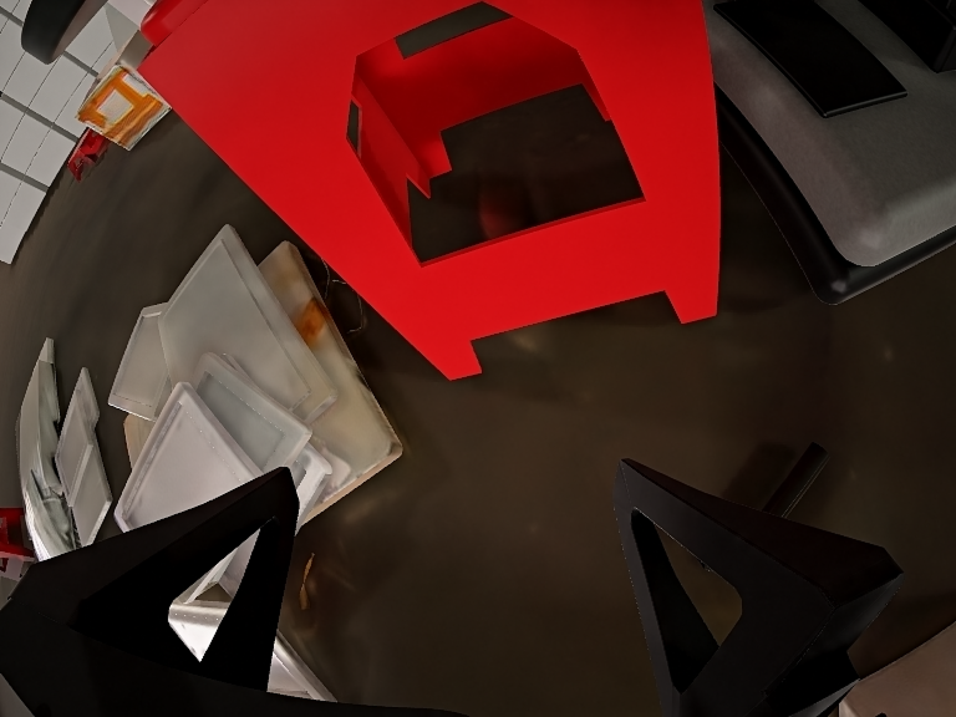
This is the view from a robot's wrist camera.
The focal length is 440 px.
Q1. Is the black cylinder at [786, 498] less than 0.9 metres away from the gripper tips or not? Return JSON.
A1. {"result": true}

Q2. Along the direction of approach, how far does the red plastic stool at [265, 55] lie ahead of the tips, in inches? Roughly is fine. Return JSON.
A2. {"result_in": 4}

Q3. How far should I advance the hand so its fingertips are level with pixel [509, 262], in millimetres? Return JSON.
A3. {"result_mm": 235}

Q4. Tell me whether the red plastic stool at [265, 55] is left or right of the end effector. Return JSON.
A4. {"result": "left"}

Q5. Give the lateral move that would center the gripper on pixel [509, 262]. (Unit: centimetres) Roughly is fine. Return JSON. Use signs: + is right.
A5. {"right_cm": 4}

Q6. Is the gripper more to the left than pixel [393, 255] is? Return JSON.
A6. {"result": false}

